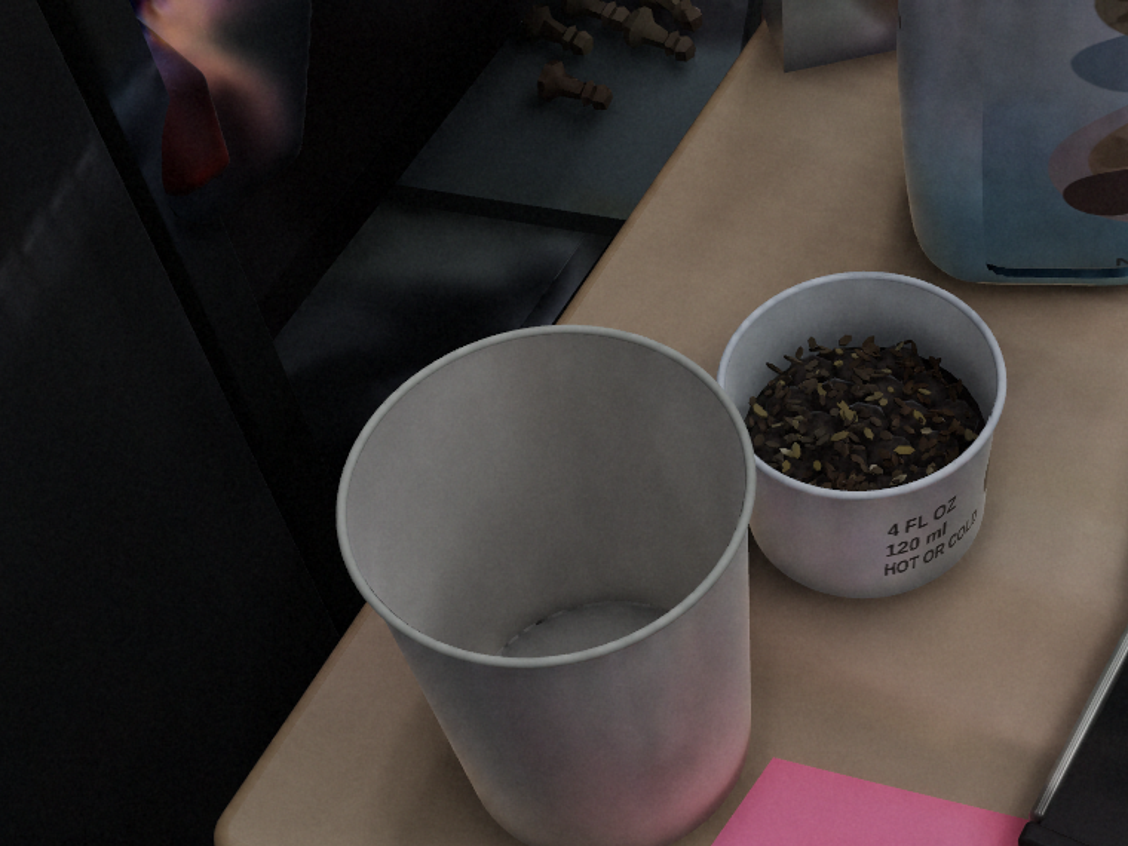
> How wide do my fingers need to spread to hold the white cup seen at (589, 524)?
95 millimeters
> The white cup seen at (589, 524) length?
141 millimeters
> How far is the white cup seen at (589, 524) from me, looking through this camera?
637 millimeters
